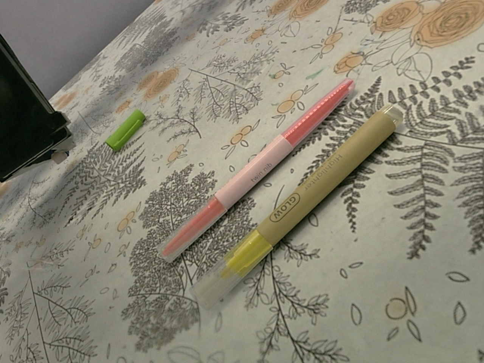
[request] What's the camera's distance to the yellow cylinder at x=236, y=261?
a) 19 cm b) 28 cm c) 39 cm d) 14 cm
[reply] a
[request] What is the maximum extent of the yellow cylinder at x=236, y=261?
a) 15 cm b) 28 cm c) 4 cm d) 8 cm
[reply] c
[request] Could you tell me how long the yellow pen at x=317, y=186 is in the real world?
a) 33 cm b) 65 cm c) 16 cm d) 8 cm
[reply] d
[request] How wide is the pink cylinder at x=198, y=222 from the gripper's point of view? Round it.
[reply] 1 cm.
